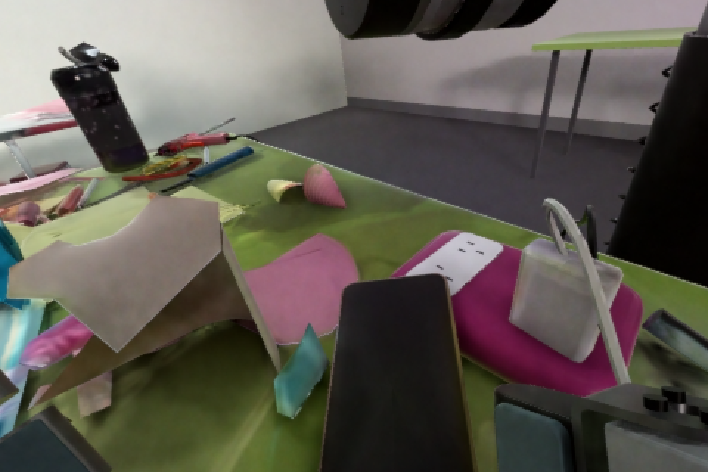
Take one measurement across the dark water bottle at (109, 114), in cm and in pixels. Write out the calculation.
Real span ≈ 24.3 cm
Edges: (70, 49), (141, 166)
Apparent span = √((141 - 70)² + (166 - 49)²) = 137 px
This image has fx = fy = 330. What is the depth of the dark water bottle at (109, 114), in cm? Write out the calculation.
Depth = focal length · real span / apparent span = 330 · 24.3 / 137 = 58.5 cm
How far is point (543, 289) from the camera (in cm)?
16.4
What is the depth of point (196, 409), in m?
0.203
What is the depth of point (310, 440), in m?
0.181
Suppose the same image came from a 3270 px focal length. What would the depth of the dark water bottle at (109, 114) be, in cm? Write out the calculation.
Depth = focal length · real span / apparent span = 3270 · 24.3 / 137 = 580.0 cm
